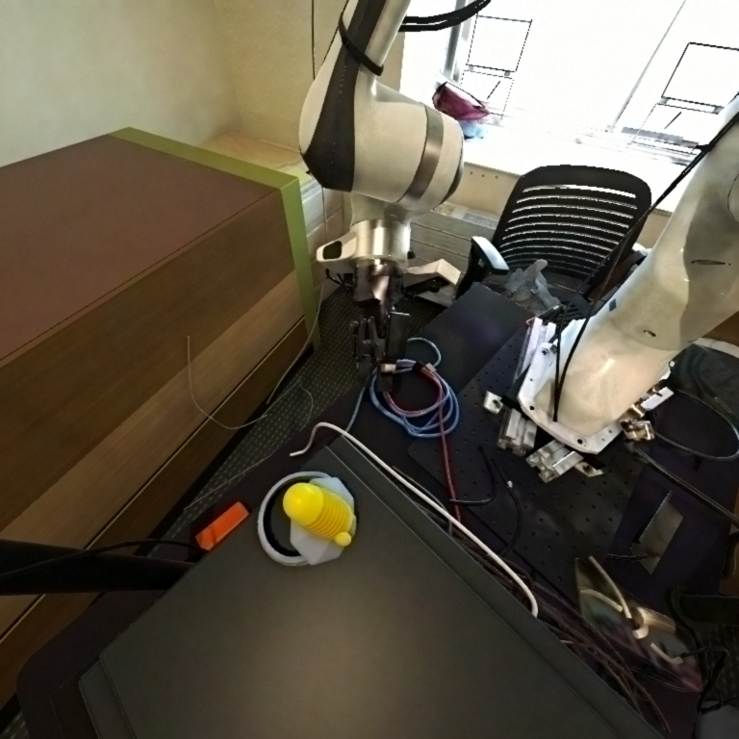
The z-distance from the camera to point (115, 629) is 37 centimeters.
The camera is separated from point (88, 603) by 84 centimeters.
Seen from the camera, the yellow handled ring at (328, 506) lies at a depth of 24 centimeters.
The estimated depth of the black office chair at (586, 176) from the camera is 91 centimeters.
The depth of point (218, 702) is 24 centimeters.
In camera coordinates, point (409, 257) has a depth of 41 centimeters.
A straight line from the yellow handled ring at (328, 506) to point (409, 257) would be 33 centimeters long.
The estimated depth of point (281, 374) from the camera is 131 centimeters.
